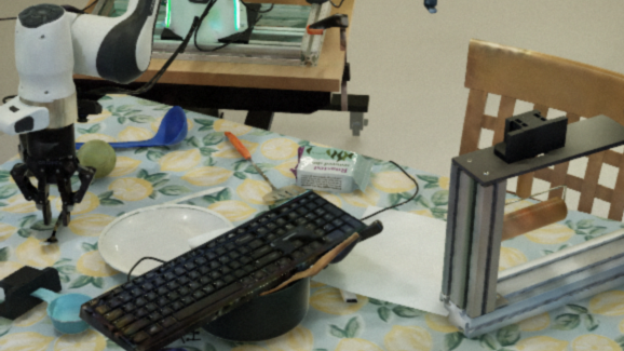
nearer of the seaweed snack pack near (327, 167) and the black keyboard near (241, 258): The black keyboard.
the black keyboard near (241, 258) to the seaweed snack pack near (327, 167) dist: 0.4 m.
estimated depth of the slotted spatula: 2.4 m.
